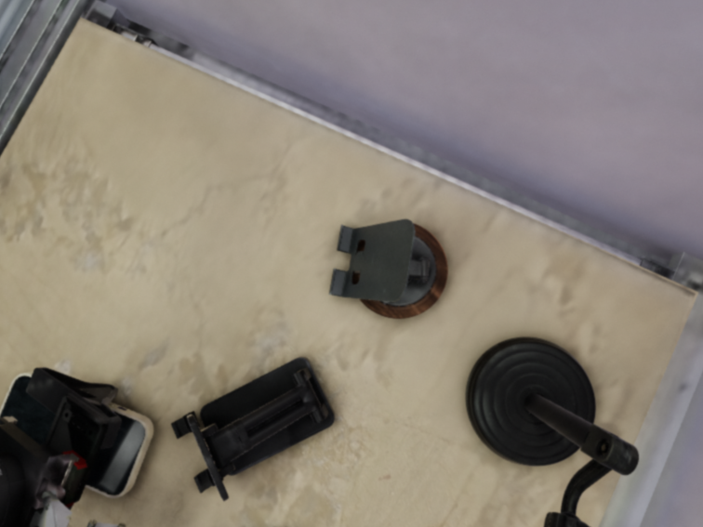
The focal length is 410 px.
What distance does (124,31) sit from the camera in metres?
0.467

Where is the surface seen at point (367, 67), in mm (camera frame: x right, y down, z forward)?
(14, -172, 361)

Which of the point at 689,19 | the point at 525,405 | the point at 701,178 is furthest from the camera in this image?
the point at 525,405

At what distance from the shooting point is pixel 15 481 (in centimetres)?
28.2

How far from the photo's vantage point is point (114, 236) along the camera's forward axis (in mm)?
428

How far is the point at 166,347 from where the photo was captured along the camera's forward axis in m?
0.412

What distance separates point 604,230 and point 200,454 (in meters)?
0.472

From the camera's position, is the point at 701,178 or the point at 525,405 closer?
the point at 701,178

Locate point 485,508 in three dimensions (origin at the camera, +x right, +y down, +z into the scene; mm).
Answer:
(122, 224, 375)

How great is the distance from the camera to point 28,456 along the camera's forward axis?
0.291 m

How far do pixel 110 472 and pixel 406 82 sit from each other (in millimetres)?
448

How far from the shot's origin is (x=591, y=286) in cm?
38.9

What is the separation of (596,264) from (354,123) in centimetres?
29.4

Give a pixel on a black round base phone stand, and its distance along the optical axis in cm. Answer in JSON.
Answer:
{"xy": [525, 427], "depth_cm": 36.1}

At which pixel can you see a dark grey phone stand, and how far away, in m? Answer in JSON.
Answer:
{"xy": [400, 264], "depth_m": 0.324}

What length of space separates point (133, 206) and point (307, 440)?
296 millimetres

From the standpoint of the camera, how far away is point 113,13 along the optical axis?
470mm

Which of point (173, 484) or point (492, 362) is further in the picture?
point (173, 484)

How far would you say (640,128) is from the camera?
27.1cm
